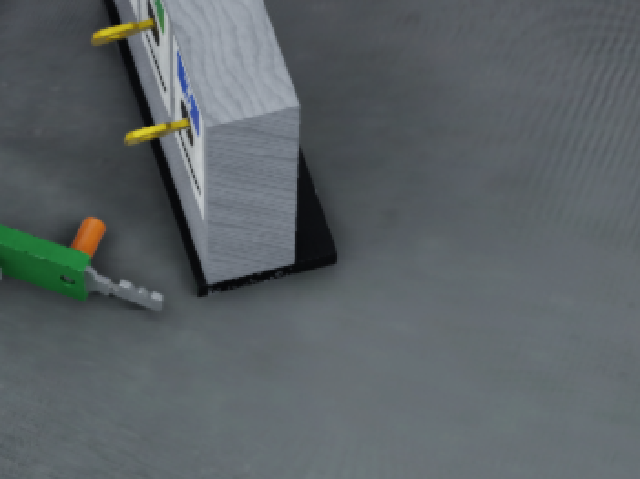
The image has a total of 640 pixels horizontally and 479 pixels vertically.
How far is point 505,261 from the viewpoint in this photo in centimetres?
213.2

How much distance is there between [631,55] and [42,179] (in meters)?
0.363

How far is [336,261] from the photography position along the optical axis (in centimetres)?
212.5

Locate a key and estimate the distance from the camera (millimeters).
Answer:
[93, 281], 2095 millimeters

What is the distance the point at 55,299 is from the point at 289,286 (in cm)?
13.5

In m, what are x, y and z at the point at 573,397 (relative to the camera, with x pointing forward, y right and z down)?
(2.086, 0.144, 0.090)

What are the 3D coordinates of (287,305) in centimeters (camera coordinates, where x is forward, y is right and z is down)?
(211.4, -1.9, 3.8)

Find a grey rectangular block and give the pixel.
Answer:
[225,30]

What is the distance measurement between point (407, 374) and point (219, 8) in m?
0.245

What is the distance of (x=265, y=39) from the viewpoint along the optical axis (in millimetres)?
1994

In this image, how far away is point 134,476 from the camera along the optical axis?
2.054m

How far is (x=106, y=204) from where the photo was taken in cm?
214.6

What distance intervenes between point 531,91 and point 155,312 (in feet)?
0.886

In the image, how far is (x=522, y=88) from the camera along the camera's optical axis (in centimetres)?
219.5

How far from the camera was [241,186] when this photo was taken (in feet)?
6.643

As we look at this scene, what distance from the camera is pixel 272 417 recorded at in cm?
207.5
